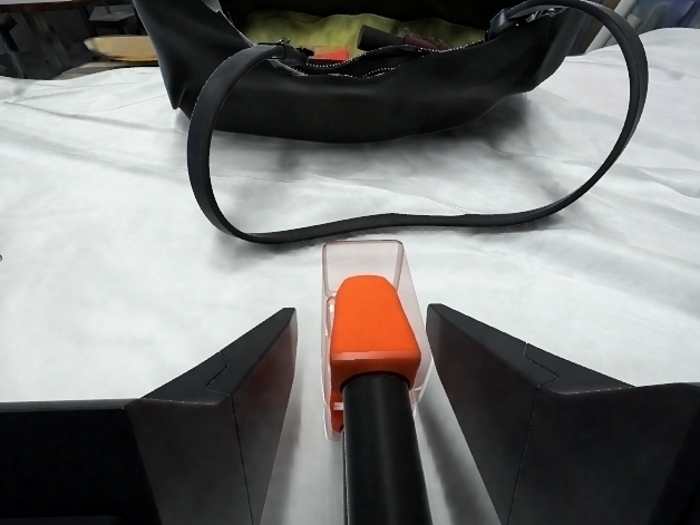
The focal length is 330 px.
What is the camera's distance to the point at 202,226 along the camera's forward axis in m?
0.197

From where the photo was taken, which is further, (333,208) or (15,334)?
(333,208)

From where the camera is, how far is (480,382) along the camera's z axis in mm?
75

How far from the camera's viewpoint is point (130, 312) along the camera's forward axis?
152 millimetres

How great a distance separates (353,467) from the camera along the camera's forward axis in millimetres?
70

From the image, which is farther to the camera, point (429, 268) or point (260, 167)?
point (260, 167)

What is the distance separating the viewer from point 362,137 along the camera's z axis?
0.882 ft

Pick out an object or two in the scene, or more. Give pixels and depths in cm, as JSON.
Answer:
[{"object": "black bag", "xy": [361, 107], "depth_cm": 24.1}]

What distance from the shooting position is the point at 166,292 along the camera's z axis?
0.164m

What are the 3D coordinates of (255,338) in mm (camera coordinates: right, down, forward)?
(-23, 18, 79)

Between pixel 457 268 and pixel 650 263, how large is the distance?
0.286 feet

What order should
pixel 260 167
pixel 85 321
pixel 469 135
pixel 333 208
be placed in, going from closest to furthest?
pixel 85 321
pixel 333 208
pixel 260 167
pixel 469 135

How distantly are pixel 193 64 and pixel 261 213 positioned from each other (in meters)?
0.115

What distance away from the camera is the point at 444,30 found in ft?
1.012

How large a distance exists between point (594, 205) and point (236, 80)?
211mm

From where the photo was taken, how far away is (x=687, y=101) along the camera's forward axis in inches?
13.73

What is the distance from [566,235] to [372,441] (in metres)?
0.162

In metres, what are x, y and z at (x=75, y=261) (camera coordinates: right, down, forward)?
(-0.148, -0.001, 0.175)
